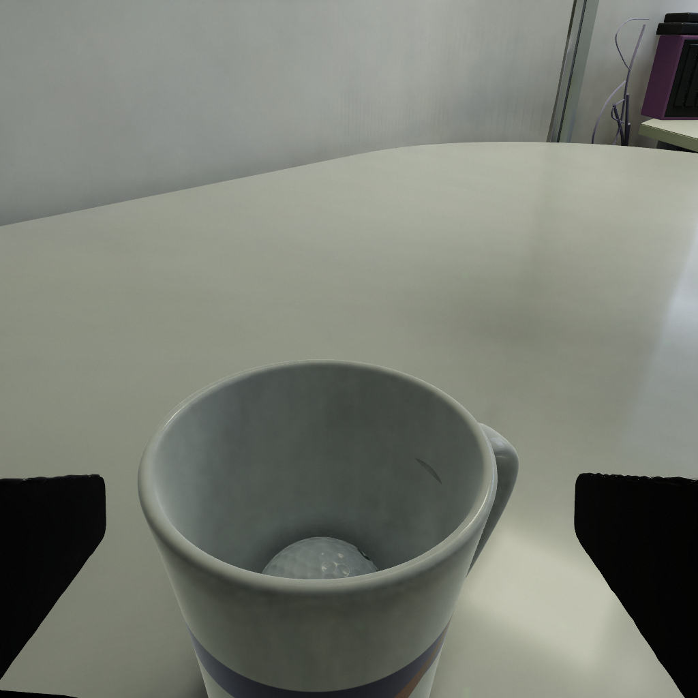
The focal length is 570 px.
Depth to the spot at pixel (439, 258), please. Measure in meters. about 0.547 m
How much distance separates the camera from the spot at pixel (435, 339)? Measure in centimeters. about 40.2 cm
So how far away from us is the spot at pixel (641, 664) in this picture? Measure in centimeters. about 19.5 cm
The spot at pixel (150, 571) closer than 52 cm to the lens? yes
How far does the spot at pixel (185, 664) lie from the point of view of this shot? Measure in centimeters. about 19.2 cm
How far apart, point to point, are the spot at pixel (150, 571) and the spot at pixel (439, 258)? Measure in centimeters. about 40.1 cm
